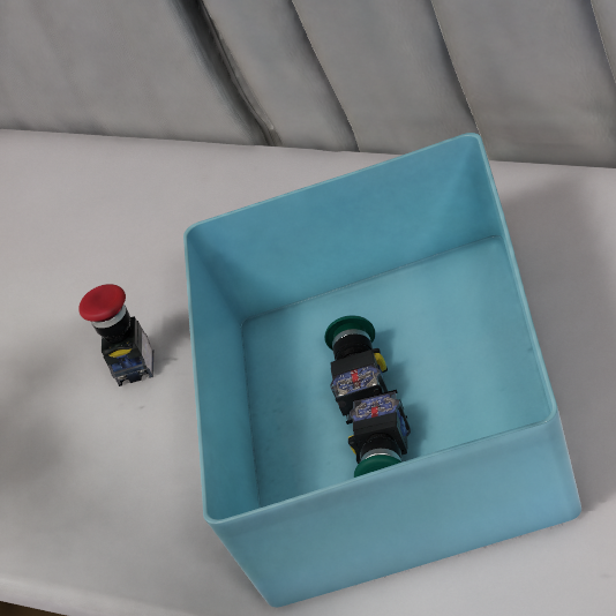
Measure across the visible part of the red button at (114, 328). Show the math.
Actual size ~ 8.3 cm
Opposite edges: (94, 288), (141, 380)
Apparent size = sqrt((141 - 94)**2 + (380 - 288)**2) = 103 px
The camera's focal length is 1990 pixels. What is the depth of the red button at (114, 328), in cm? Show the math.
Depth = focal length * actual size / apparent size = 1990 * 8.3 / 103 = 160.4 cm
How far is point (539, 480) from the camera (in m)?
1.285
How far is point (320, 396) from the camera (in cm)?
148.0
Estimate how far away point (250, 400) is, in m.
1.500
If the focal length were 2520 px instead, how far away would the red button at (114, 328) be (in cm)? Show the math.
Depth = focal length * actual size / apparent size = 2520 * 8.3 / 103 = 203.1 cm
